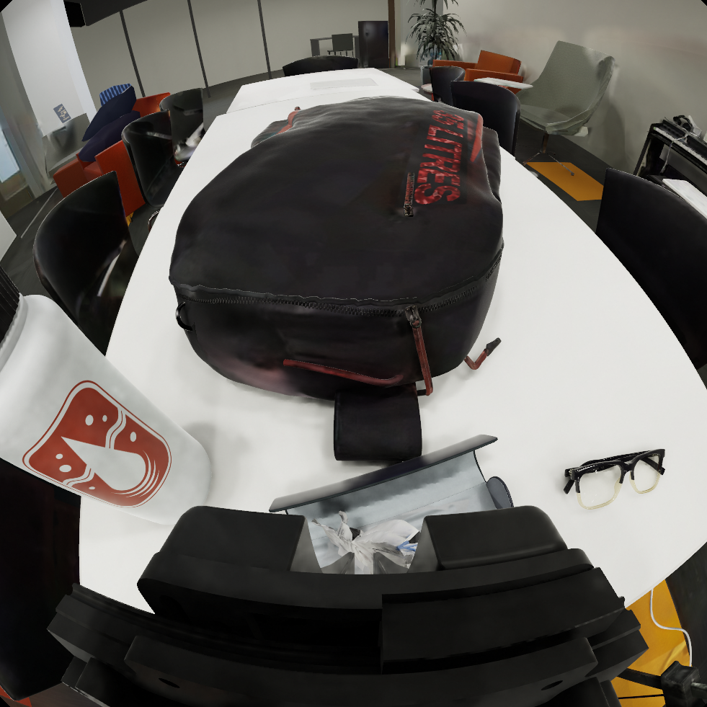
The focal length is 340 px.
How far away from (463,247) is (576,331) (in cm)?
21.0

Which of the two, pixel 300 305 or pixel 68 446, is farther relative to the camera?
pixel 300 305

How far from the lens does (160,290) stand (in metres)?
0.422

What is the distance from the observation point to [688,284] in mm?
472

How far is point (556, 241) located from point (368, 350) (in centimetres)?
39.3

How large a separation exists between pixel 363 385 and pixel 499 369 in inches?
5.77

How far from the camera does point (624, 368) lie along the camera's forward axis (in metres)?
0.305

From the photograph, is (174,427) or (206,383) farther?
(206,383)

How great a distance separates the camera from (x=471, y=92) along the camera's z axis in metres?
0.994

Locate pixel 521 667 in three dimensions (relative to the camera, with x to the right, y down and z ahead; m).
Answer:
(0.016, 0.030, 0.020)

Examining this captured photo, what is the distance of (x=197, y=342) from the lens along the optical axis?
257mm

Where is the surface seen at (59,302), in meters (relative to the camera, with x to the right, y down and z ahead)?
(-0.538, -0.094, 0.455)

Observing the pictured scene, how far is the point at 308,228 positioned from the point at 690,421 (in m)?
0.466

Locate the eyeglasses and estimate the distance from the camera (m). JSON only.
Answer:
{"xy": [591, 487], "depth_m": 0.222}

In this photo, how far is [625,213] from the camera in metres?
0.572

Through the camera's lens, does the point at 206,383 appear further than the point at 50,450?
Yes

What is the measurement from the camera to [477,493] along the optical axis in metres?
0.251

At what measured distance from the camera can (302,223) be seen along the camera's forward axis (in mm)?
245

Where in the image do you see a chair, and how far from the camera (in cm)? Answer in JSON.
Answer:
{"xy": [151, 163], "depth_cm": 113.4}
